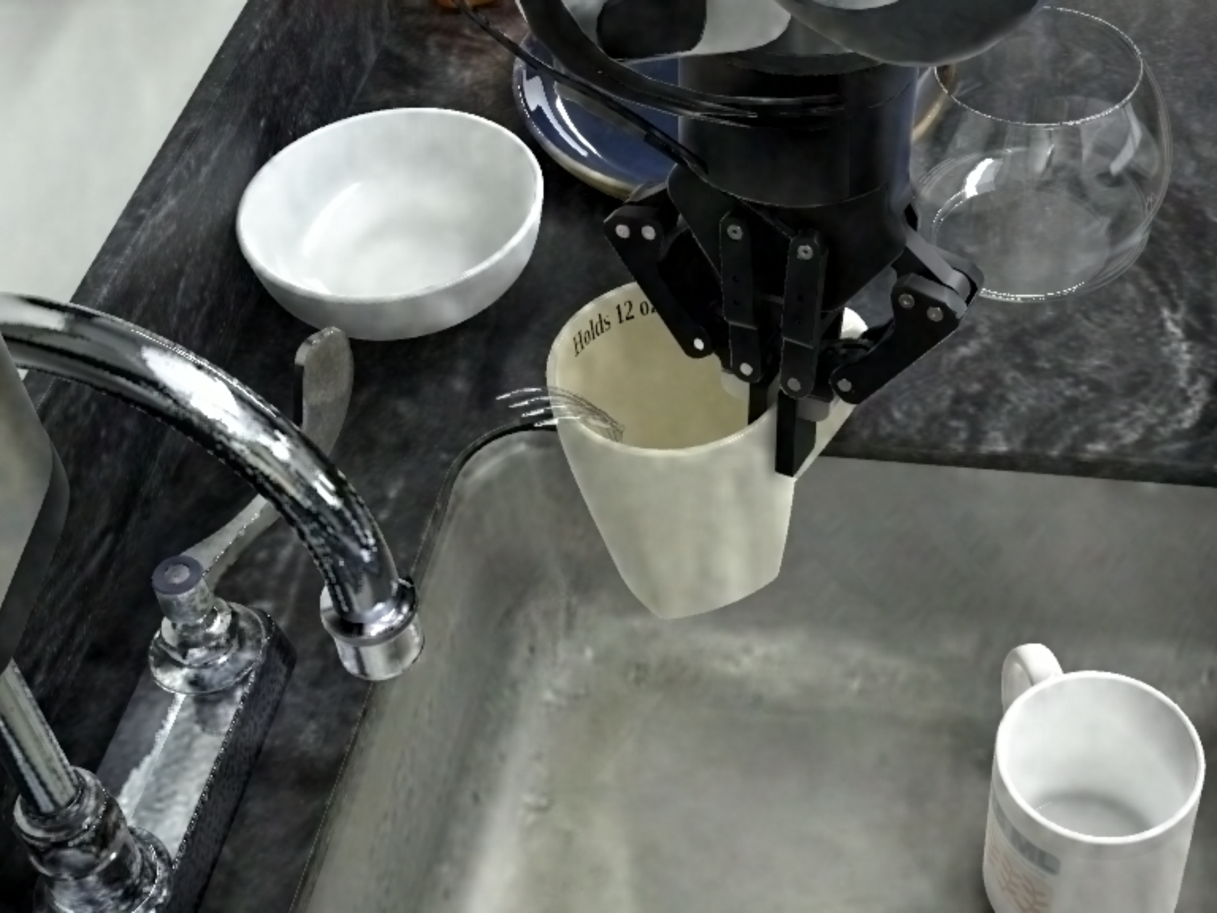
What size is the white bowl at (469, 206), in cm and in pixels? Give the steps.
True size ≈ 13.7 cm
Edge pixels: (236, 224), (538, 224)
Size in the image = 538 - 236 = 302 px
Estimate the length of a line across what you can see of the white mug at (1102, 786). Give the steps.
True size ≈ 7.9 cm
Edge pixels: (992, 775), (1200, 796)
Size in the image = √((1200 - 992)² + (796 - 775)²) = 209 px
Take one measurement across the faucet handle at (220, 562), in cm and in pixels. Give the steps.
True size ≈ 4.7 cm
Edge pixels: (160, 605), (261, 534)
Size in the image = √((261 - 160)² + (605 - 534)²) = 123 px
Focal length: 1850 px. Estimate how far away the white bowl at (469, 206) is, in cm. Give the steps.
Depth = focal length × true size / size in the image = 1850 × 13.7 / 302 = 83.9 cm
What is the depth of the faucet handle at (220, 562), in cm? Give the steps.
Depth = focal length × true size / size in the image = 1850 × 4.7 / 123 = 70.7 cm
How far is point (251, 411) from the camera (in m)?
0.413
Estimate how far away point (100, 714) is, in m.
0.704
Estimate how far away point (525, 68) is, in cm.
94.2
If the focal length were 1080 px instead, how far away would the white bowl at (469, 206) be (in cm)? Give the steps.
Depth = focal length × true size / size in the image = 1080 × 13.7 / 302 = 49.0 cm
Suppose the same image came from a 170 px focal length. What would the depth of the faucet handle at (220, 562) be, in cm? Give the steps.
Depth = focal length × true size / size in the image = 170 × 4.7 / 123 = 6.5 cm
